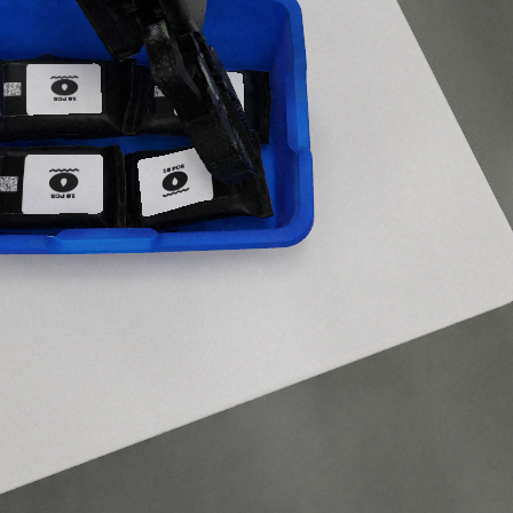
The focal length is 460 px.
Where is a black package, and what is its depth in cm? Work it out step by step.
Position in the image: (96, 202)
Edges: (49, 145), (49, 229)
Span in the image = 229 - 145 = 84 px
True span ~ 7.7 cm
Distance from the camera = focal length * true span / span in the image = 460 * 7.7 / 84 = 42.2 cm
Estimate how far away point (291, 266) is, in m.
0.424
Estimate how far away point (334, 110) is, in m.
0.470
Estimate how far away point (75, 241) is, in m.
0.349
